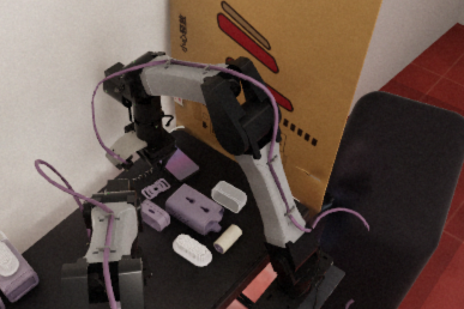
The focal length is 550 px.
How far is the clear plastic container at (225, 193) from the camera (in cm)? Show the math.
Real span ≈ 7.7 cm
Edges: (214, 187), (244, 205)
Span in the image = √((244 - 214)² + (205 - 187)²) = 35 px
Distance from the camera = focal length × real span / span in the image = 550 × 7.7 / 35 = 121.0 cm
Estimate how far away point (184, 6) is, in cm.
110.8
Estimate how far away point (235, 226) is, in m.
1.182
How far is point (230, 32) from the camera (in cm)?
106.0
